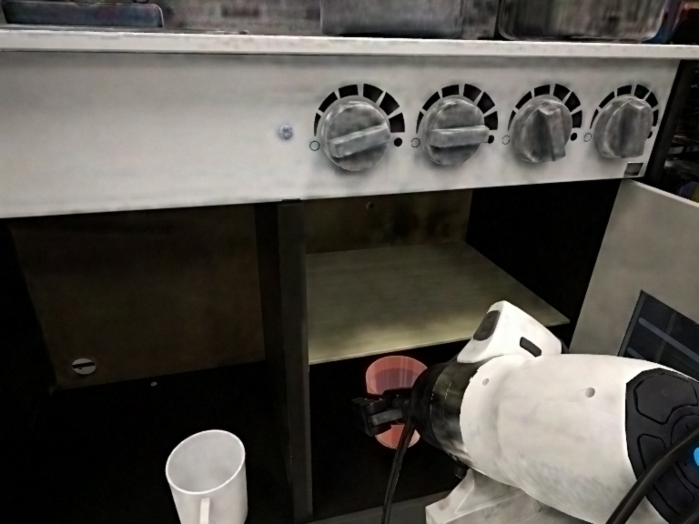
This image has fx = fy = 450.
more distant: the hob knob at 623,120 or the white mug at 193,469: the white mug
the white mug at 193,469 → the hob knob at 623,120 length: 0.50 m
pixel 568,184 distance to camera: 0.46 m
